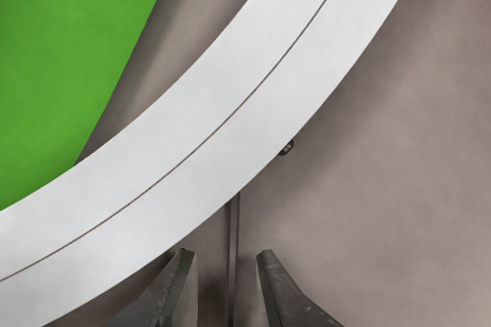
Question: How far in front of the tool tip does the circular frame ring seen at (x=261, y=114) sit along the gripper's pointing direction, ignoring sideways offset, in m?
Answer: About 0.009 m.

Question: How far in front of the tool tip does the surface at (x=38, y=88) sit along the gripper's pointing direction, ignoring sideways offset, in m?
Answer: About 0.035 m.

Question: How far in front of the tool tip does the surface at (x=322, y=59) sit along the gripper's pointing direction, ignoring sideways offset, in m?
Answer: About 0.019 m.

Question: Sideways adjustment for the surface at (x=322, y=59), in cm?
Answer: Right 2.2 cm.

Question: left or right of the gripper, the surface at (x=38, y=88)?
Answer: Left.

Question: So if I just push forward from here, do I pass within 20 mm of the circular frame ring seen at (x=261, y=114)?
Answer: Nope.

